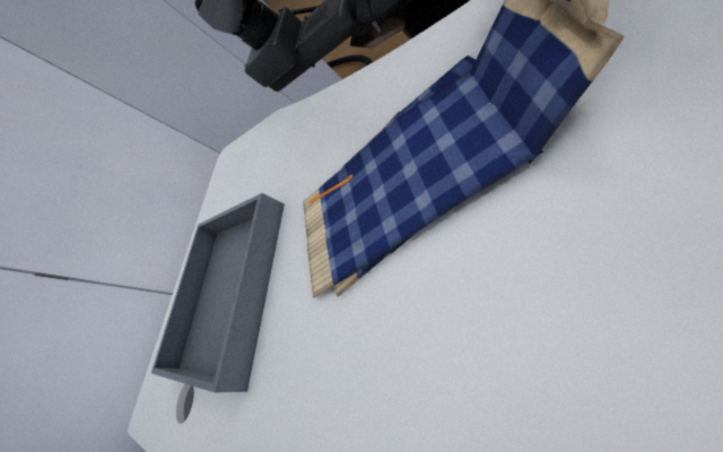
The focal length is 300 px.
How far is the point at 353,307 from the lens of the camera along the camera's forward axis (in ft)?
0.949

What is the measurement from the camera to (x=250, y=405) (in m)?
0.338

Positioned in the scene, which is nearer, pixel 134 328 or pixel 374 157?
pixel 374 157

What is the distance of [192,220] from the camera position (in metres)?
0.720

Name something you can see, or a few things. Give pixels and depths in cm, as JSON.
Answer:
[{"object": "box", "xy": [226, 281], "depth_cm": 47.1}, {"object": "blue plaid cloth", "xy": [357, 218], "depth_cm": 31.5}]

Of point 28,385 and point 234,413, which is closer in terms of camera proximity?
point 234,413

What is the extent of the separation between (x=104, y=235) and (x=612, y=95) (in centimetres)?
77.5

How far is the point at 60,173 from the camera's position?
560mm

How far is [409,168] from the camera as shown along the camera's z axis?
289 millimetres

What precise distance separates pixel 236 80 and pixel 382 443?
1.068 m

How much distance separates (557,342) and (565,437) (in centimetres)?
4.8

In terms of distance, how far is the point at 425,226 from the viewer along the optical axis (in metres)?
0.256

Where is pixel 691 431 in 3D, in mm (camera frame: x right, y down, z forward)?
(148, 92, 135)

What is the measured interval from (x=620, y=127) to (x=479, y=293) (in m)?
0.142

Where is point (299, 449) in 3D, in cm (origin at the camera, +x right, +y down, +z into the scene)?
(-5.6, 20.2, 27.2)

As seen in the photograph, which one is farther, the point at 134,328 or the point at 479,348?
the point at 134,328

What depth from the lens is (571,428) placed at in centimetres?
16.0

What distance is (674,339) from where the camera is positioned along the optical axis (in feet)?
0.484
